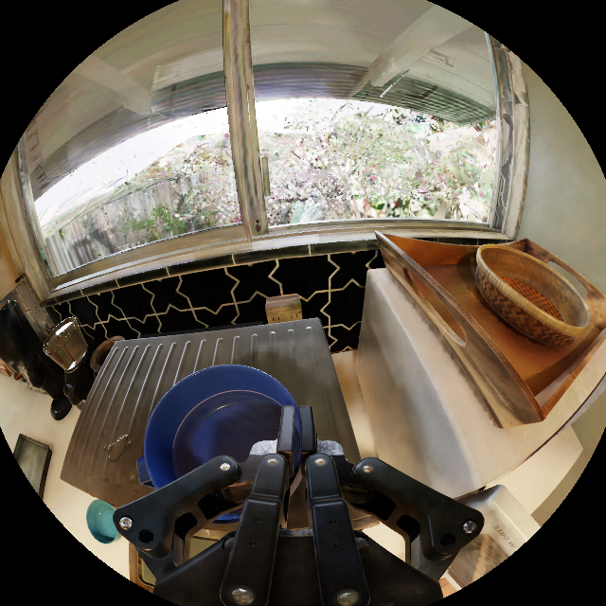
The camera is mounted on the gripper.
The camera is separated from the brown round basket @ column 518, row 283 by 12.0 in.
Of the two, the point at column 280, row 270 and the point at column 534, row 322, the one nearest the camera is the point at column 534, row 322.
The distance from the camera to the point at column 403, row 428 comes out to 10.2 in.
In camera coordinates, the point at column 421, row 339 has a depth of 9.7 in.
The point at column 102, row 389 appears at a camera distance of 9.7 in.
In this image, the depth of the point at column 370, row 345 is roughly 16.3 in.
